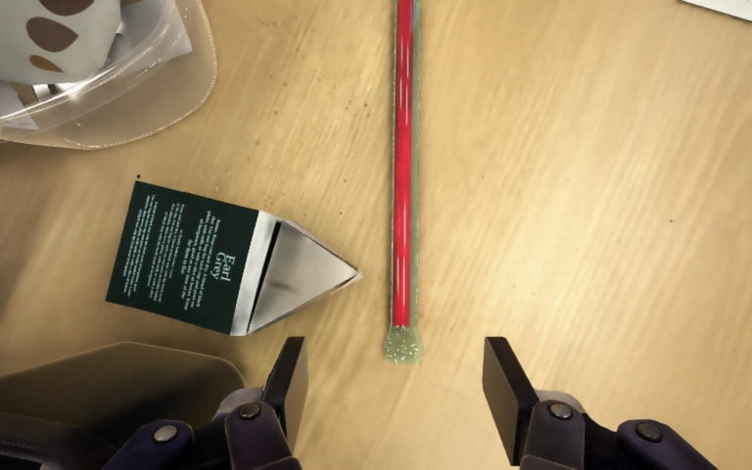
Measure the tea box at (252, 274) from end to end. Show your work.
Physical size ~ 12.4 cm
Edge pixels: (120, 241), (330, 294)
Size in pixels = sqrt((330 - 120)**2 + (294 - 241)**2) = 217 px
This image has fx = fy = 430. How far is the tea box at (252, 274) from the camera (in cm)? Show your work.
Distance from the camera = focal length * physical size / size in pixels = 430 * 12.4 / 217 = 24.6 cm
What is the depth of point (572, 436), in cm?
9.7
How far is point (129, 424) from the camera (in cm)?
16.7
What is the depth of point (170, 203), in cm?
23.4
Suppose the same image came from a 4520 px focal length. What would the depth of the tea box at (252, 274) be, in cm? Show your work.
Distance from the camera = focal length * physical size / size in pixels = 4520 * 12.4 / 217 = 258.3 cm
